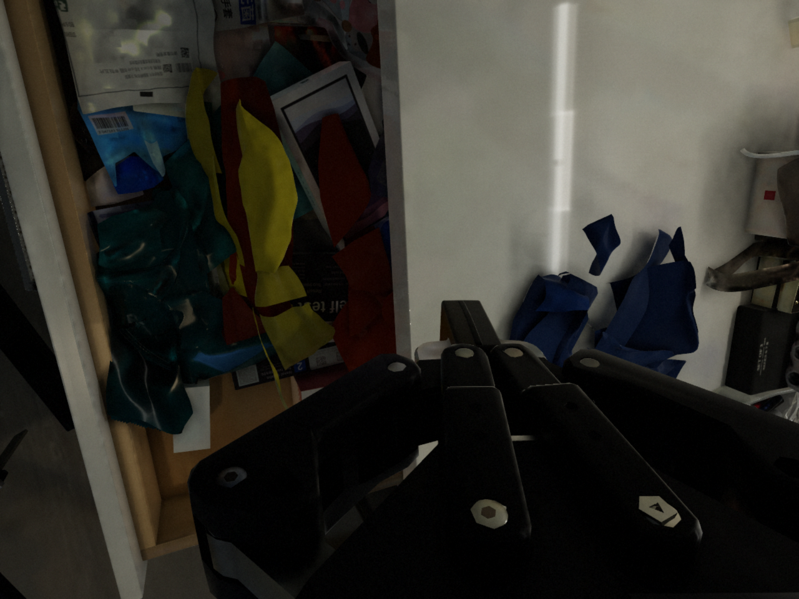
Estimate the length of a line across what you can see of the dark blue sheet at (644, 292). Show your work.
True span: about 9.5 cm
Opposite edges: (608, 283), (692, 306)
Span in pixels = sqrt((692 - 608)^2 + (306 - 283)^2) = 87 px
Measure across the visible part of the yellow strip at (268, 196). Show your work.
True span: about 16.2 cm
Opposite edges: (259, 121), (282, 301)
Span in pixels = sqrt((282 - 259)^2 + (301 - 121)^2) = 181 px
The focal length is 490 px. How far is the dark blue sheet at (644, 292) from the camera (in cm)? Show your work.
Depth = focal length * true span / span in pixels = 490 * 9.5 / 87 = 53.5 cm
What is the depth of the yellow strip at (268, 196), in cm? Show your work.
Depth = focal length * true span / span in pixels = 490 * 16.2 / 181 = 43.9 cm
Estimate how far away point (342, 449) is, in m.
0.104
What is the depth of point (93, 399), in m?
0.444
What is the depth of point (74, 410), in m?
0.438
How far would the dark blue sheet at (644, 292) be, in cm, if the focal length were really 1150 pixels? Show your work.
Depth = focal length * true span / span in pixels = 1150 * 9.5 / 87 = 125.6 cm
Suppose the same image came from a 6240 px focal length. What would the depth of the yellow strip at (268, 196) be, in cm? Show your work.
Depth = focal length * true span / span in pixels = 6240 * 16.2 / 181 = 558.5 cm
